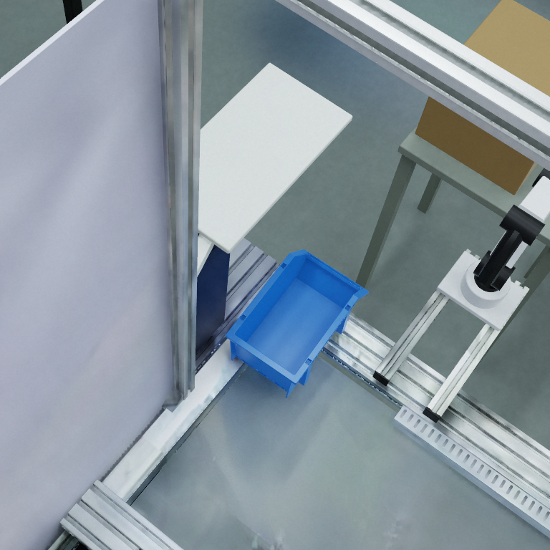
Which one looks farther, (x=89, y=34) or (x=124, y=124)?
(x=124, y=124)

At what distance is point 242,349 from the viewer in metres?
1.53

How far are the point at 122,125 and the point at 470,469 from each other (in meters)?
0.98

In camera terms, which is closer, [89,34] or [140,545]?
[89,34]

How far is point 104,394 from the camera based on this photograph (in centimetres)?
122.9

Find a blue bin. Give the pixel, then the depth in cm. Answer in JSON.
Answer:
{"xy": [290, 325], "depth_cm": 161.5}

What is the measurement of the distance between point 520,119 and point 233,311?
1092mm

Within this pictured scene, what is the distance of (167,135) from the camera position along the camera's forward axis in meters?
0.89

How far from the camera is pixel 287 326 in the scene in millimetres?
1613

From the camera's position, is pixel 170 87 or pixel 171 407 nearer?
pixel 170 87

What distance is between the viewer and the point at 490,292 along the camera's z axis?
62.85 inches

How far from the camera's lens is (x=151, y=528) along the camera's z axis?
1.44 meters

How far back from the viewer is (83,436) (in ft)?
4.15

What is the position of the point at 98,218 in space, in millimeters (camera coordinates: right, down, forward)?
(-175, -56, 881)

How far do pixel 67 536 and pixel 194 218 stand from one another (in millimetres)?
690

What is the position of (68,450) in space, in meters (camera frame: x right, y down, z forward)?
(-0.288, 0.244, 1.243)

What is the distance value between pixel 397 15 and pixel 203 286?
80.7cm

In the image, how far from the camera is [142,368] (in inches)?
51.57
